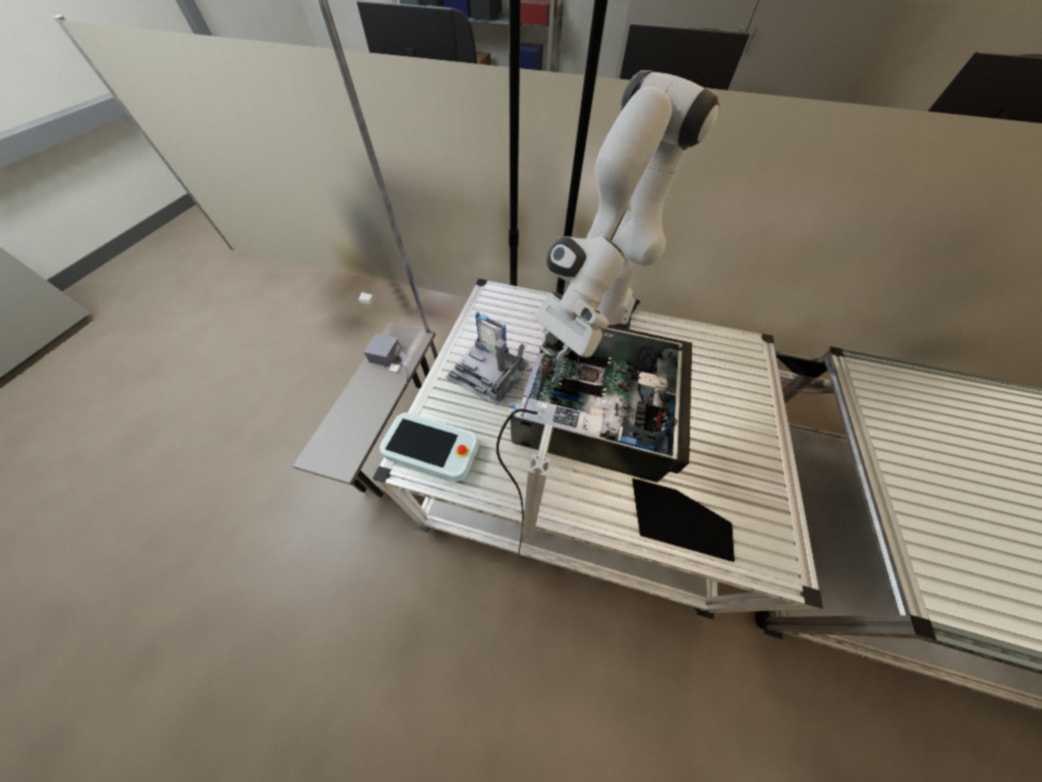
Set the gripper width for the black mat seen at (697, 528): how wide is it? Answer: Roughly 5.6 in
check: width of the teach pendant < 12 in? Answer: Yes
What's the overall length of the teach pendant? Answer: Roughly 10.6 in
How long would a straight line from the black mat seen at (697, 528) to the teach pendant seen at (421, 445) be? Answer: Roughly 31.3 in
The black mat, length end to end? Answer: Roughly 10.1 in
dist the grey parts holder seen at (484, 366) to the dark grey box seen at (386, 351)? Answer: Roughly 22.9 in
